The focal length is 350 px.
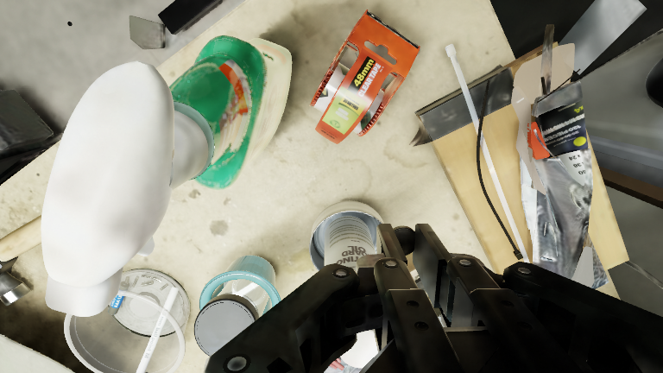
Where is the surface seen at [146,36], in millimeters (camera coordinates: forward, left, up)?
(1153, 605, 489)

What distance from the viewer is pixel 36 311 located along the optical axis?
424 millimetres

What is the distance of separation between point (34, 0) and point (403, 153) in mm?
1384

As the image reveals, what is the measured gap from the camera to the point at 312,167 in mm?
374

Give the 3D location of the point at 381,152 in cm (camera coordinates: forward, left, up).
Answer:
(37.0, -5.2, 3.6)

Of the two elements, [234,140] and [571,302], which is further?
[234,140]

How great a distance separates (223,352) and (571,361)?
0.078 metres

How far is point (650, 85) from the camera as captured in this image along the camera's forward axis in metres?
0.875

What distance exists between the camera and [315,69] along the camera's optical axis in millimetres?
343

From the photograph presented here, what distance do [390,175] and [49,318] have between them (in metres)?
0.443

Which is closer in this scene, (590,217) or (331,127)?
(331,127)

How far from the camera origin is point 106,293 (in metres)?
0.118

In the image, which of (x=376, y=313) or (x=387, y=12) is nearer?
(x=376, y=313)

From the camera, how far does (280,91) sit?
0.288m

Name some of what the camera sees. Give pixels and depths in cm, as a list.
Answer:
- orange tape dispenser (380, 58): 28.9 cm
- wooden board (454, 123): 34.3 cm
- white zip tie (526, 260): 38.7 cm

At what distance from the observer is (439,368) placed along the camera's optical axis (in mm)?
74

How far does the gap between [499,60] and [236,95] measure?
277 millimetres

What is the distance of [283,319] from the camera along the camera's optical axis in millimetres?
97
